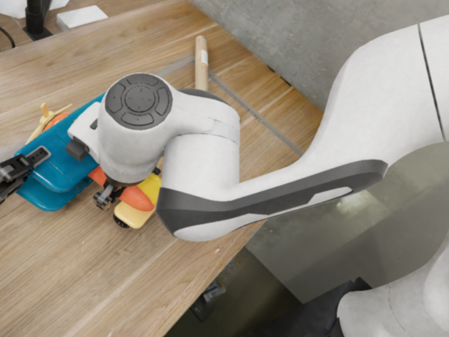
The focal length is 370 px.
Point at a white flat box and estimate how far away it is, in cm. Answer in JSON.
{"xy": [95, 13], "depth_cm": 112.3}
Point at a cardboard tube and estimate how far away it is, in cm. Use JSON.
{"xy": [201, 61], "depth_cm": 109.1}
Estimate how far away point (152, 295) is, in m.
0.693
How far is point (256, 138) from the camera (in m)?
1.027
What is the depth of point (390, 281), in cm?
135.1
